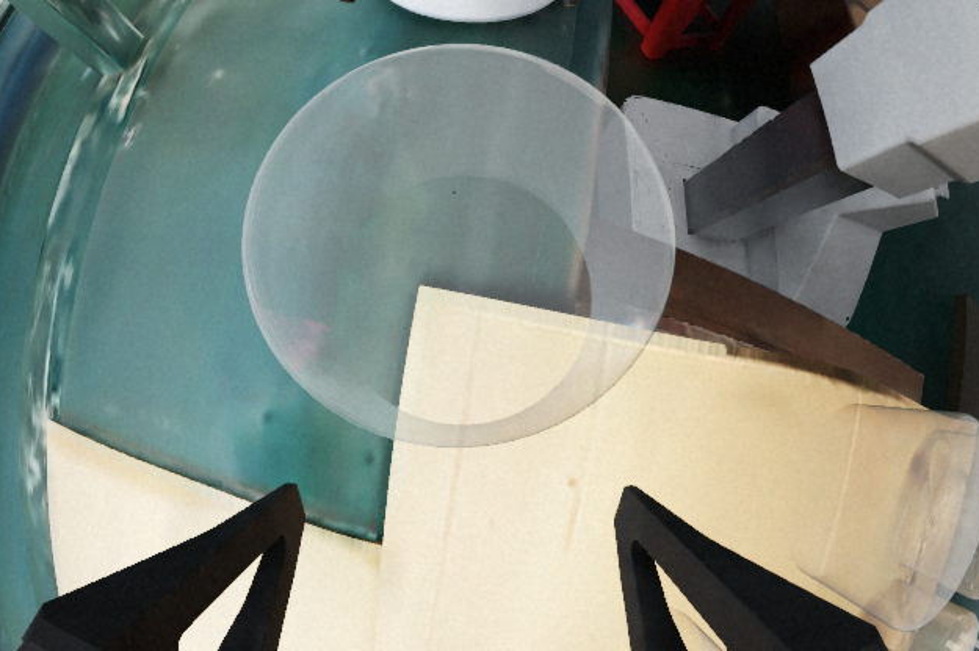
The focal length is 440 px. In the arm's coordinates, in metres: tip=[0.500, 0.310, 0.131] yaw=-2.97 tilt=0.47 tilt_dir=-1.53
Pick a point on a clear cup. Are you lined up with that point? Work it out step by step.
Clear cup: pixel (390, 146)
Going straight down, the gripper lands at: (449, 426)
Offset right in the picture ≈ -0.025 m
Offset up in the picture ≈ 0.110 m
Picture right, in the arm's axes = (cos(yaw), sin(yaw)) = (cos(-2.97), sin(-2.97)) = (-0.985, -0.171)
Picture up, in the arm's axes = (-sin(yaw), cos(yaw)) = (0.171, -0.985)
Move = offset right × picture right + offset up × picture up = -0.025 × (-0.985, -0.171) + 0.110 × (0.171, -0.985) = (0.043, -0.104) m
Target = tip + move = (0.500, 0.310) + (0.043, -0.104) = (0.543, 0.206) m
Distance to move = √(0.043² + (-0.104)²) = 0.113 m
Lined up (within 0.02 m)? 0.113 ≥ 0.02, so no
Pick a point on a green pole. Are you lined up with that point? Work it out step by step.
Green pole: pixel (105, 38)
Going straight down, the gripper lands at: (449, 426)
Offset right in the picture ≈ -0.301 m
Offset up in the picture ≈ 0.304 m
Picture right, in the arm's axes = (cos(yaw), sin(yaw)) = (cos(-2.97), sin(-2.97)) = (-0.985, -0.171)
Picture up, in the arm's axes = (-sin(yaw), cos(yaw)) = (0.171, -0.985)
Move = offset right × picture right + offset up × picture up = -0.301 × (-0.985, -0.171) + 0.304 × (0.171, -0.985) = (0.348, -0.248) m
Target = tip + move = (0.500, 0.310) + (0.348, -0.248) = (0.848, 0.062) m
Distance to move = √(0.348² + (-0.248)²) = 0.427 m
Lined up (within 0.02 m)? 0.427 ≥ 0.02, so no
